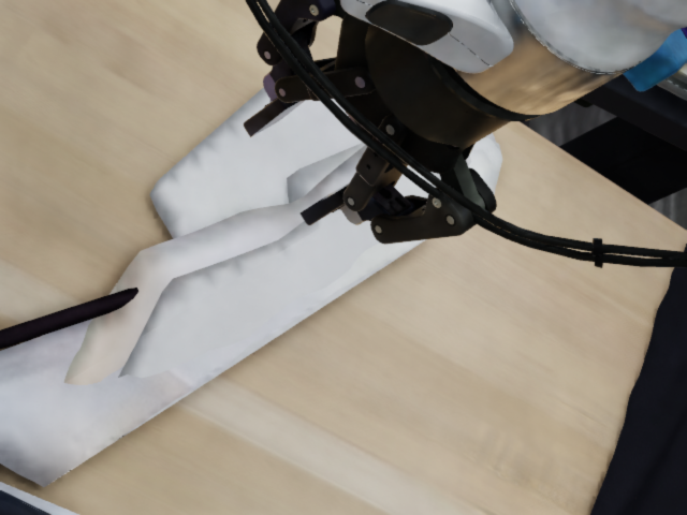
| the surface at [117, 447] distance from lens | 85 cm |
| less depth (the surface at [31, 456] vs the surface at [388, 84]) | the surface at [388, 84] |
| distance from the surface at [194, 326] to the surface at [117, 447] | 8 cm |
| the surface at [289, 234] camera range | 93 cm |
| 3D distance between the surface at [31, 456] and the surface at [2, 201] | 14 cm |
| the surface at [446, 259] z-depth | 100 cm |
